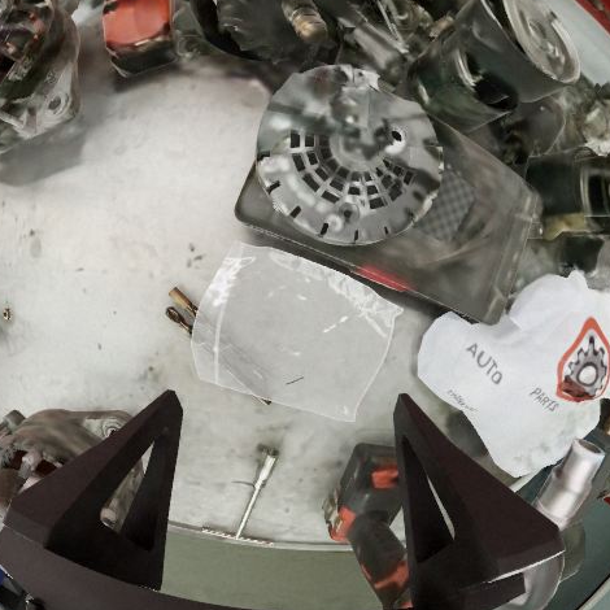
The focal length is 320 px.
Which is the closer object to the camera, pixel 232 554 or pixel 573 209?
pixel 573 209

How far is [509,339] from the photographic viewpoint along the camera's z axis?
0.213 meters

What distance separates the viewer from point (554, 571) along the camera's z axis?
0.232ft

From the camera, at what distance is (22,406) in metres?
0.227

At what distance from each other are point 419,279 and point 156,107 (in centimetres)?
24.2

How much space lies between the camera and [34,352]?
0.727ft

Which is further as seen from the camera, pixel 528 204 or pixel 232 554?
pixel 232 554

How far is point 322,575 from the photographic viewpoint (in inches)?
53.33

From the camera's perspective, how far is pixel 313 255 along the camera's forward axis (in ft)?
0.785

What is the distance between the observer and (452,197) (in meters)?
0.193

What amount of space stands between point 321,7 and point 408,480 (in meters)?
0.236

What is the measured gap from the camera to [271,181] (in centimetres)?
15.6

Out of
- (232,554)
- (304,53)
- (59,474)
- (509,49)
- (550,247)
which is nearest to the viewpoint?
(59,474)

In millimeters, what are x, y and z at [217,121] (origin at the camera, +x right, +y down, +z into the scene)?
(-68, -142, 213)

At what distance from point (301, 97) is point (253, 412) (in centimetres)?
23.1

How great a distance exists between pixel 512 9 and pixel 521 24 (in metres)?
0.010

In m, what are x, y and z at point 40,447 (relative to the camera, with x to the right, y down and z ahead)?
(-0.161, 0.084, 0.133)
